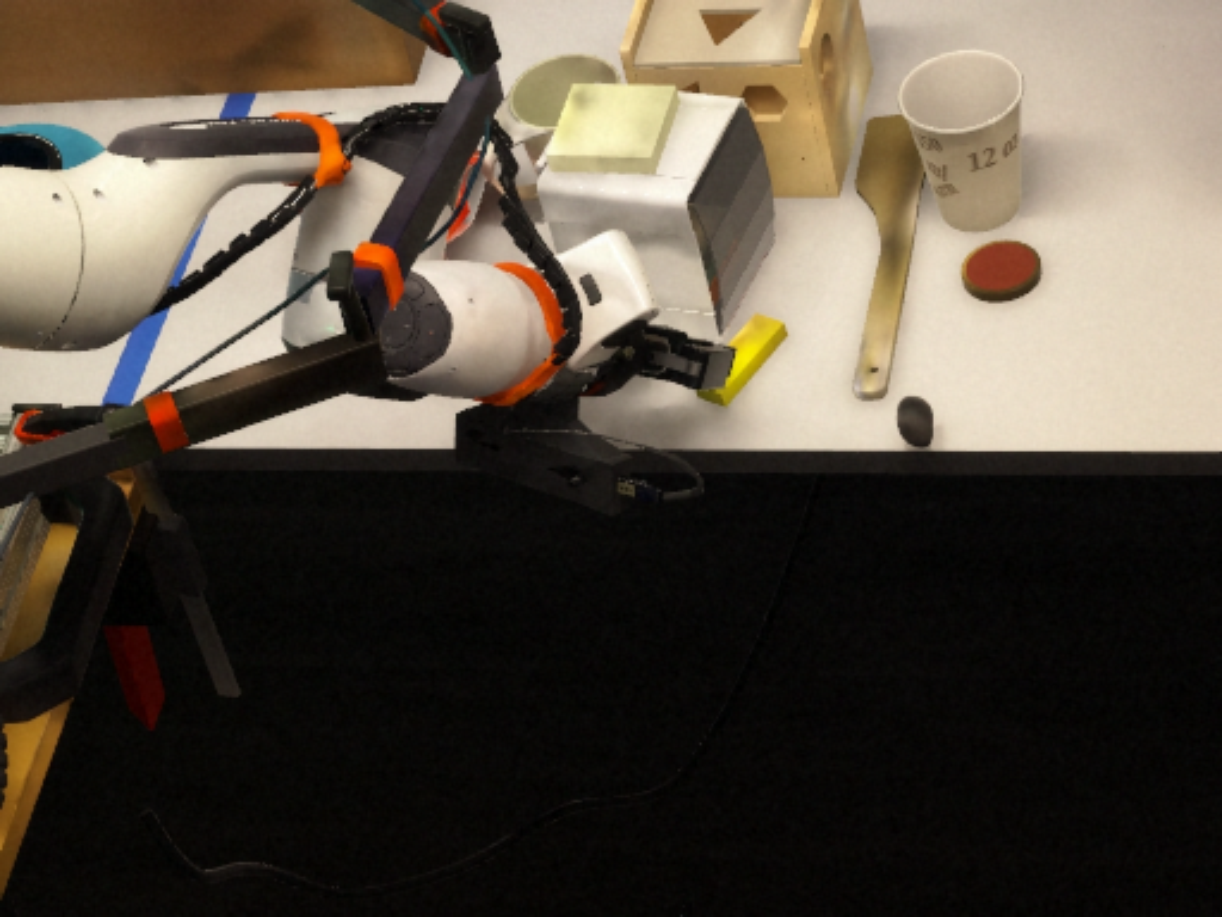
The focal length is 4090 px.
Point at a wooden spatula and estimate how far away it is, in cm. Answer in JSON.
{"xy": [879, 180], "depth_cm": 298.4}
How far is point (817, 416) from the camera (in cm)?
282.8
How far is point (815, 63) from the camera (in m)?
2.91
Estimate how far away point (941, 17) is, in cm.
311.3
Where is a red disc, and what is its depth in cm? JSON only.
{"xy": [1020, 261], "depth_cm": 288.7}
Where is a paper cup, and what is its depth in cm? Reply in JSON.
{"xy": [951, 94], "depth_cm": 292.6}
